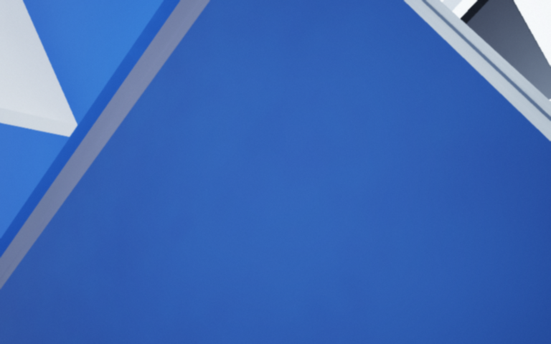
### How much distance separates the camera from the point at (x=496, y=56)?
Roughly 43.6 cm.

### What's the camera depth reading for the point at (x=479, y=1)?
Roughly 71.0 cm.

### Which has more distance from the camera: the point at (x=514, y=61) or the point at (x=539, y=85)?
The point at (x=539, y=85).

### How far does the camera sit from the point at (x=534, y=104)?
Roughly 41.6 cm.

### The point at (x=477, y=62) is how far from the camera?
Roughly 44.6 cm.

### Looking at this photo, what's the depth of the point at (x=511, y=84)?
Roughly 42.7 cm.

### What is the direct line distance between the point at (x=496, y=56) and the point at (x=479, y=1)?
Roughly 31.9 cm.

